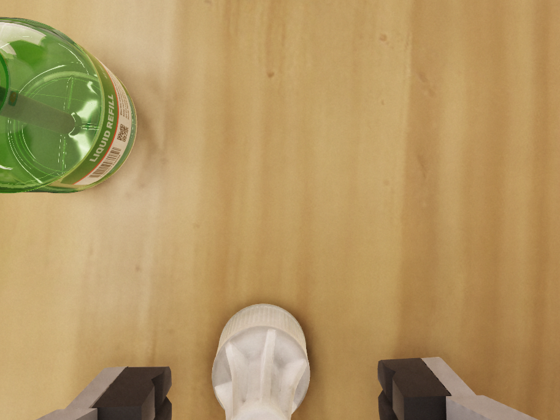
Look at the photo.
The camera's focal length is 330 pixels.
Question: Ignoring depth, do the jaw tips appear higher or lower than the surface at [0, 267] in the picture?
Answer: Lower.

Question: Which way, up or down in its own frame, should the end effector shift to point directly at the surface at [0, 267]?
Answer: Up.

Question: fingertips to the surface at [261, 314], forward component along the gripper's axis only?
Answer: ~20 mm.

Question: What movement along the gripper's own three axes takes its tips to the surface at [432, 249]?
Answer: Right by 54 mm; up by 28 mm; forward by 29 mm.

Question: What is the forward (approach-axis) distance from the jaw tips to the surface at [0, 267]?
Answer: ~27 mm.

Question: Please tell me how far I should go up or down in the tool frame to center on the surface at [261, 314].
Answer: Up by 11 mm.

